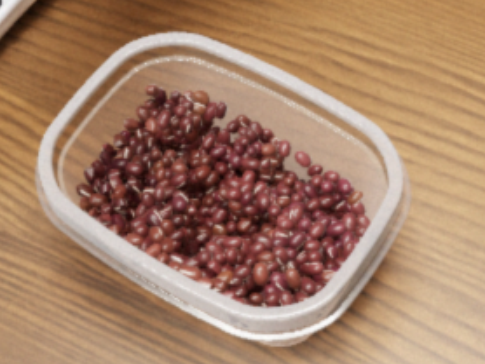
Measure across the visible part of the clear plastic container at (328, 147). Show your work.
True size ≈ 16.2 cm
Edge pixels: (75, 94), (373, 273)
Apparent size = √((373 - 75)² + (273 - 94)²) = 348 px
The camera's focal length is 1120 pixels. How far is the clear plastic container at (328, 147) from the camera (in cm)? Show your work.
Distance from the camera = focal length · true size / apparent size = 1120 · 16.2 / 348 = 52.1 cm
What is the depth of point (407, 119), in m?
0.596
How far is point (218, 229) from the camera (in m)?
0.539
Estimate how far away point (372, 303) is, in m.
0.540
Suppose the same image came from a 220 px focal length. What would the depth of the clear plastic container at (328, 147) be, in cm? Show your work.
Distance from the camera = focal length · true size / apparent size = 220 · 16.2 / 348 = 10.2 cm
